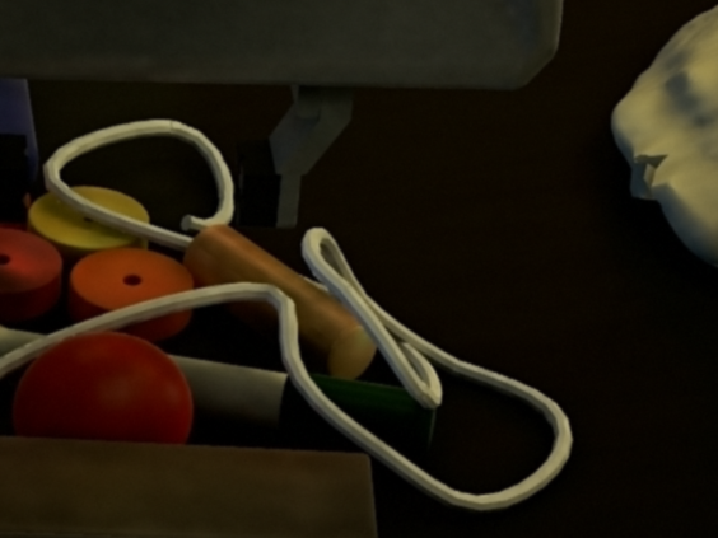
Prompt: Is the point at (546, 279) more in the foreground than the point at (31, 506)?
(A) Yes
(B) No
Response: (B)

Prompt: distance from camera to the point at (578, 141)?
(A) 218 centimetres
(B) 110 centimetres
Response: (B)

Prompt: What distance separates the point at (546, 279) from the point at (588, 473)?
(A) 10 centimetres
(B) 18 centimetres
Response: (A)

